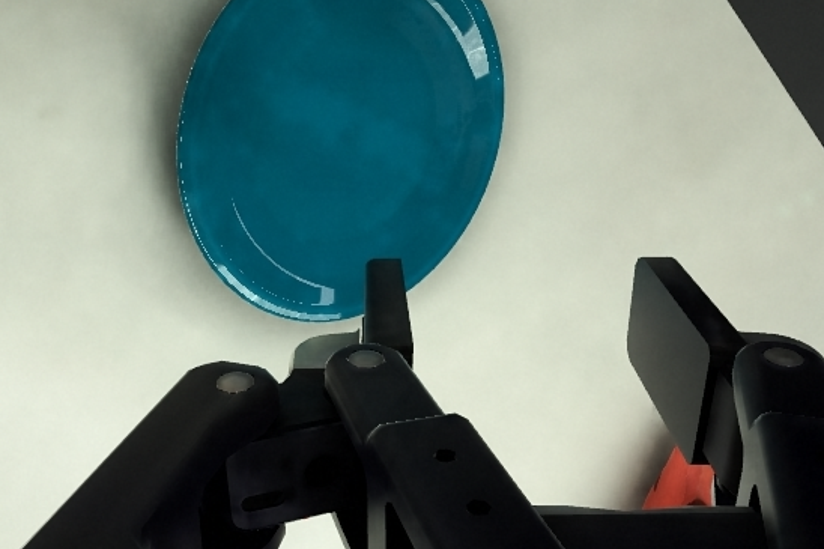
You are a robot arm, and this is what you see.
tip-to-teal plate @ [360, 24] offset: left by 30 millimetres; up by 42 millimetres; forward by 67 millimetres
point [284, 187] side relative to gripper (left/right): left
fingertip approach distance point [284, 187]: 53 millimetres
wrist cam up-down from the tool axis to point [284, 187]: up by 4 millimetres
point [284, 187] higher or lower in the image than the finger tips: higher
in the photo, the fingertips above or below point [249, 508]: above
